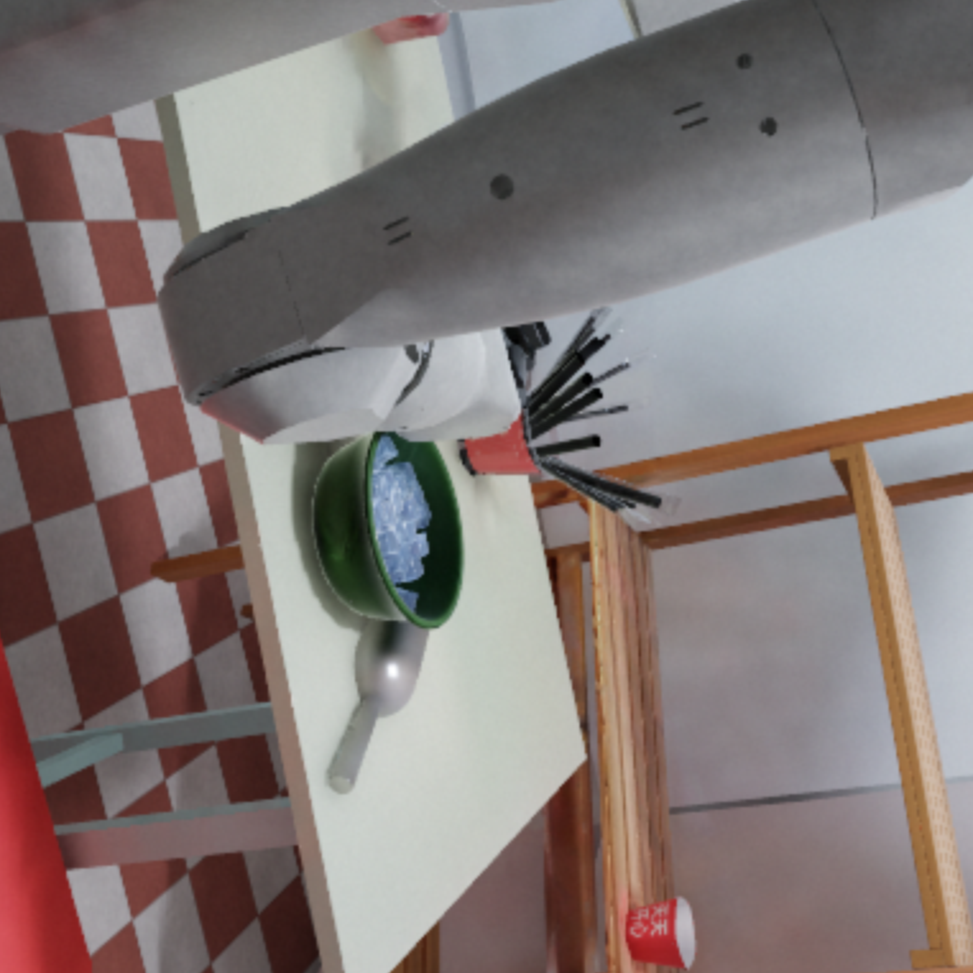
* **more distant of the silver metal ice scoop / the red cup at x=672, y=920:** The red cup
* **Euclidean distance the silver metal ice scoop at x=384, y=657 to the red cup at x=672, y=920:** 0.70 m
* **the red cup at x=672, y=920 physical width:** 0.07 m
